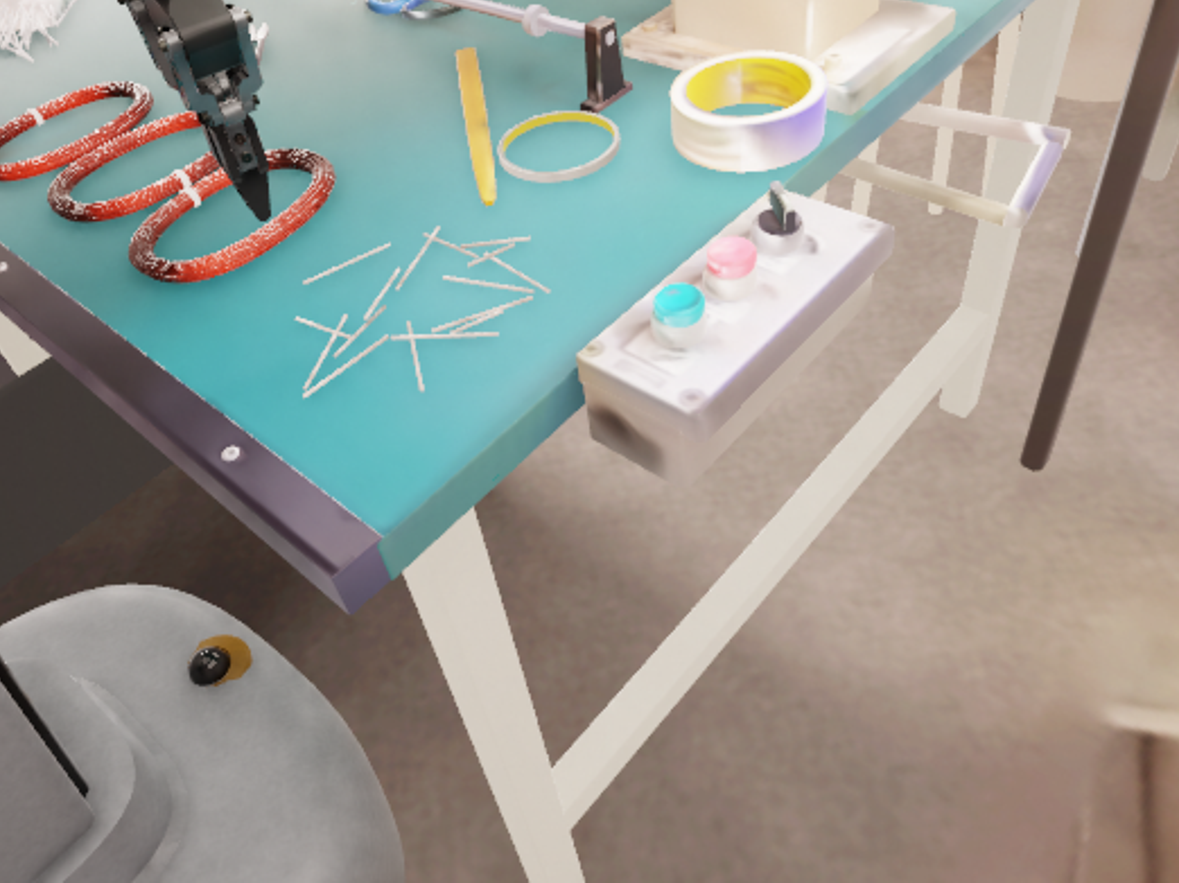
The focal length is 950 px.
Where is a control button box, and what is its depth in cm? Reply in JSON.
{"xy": [741, 369], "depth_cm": 44.0}
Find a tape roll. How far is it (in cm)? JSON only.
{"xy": [714, 89], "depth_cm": 63.7}
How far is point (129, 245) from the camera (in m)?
0.611
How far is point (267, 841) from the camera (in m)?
0.795
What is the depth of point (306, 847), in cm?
79.4
